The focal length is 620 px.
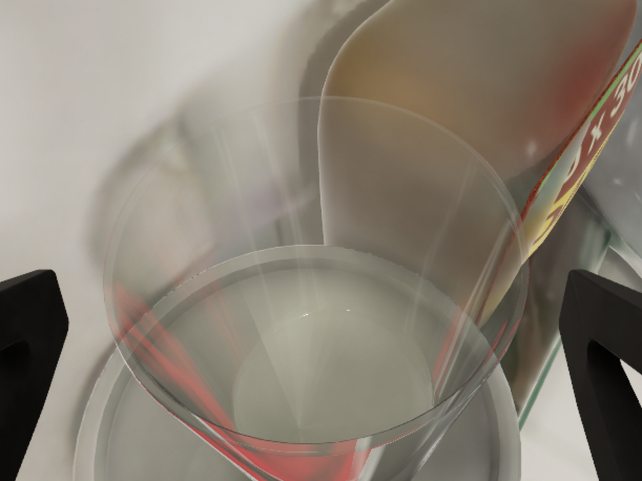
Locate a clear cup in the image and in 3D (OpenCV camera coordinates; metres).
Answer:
(276, 294), at (-0.012, 0.015, 0.171)

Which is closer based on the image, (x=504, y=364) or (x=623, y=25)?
(x=623, y=25)

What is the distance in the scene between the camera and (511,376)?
0.734 feet

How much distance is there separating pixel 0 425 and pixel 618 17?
177mm

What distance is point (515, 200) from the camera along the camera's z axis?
15.4 cm

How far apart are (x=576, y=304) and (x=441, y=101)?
0.06 metres

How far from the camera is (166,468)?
16.8 centimetres

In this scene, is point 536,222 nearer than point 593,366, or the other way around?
point 593,366

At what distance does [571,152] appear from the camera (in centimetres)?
15.5

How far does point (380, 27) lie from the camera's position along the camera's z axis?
0.534ft

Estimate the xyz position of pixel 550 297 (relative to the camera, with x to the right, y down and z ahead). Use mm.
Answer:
(93, 23, 250)

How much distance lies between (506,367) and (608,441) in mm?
126

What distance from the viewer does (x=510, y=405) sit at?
0.17 metres

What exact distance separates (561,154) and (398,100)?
4.3cm

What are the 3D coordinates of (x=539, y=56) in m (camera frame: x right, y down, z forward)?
(0.055, -0.047, 0.154)

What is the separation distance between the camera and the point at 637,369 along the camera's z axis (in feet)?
0.30

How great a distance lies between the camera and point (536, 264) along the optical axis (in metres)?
0.26

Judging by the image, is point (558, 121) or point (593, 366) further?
point (558, 121)
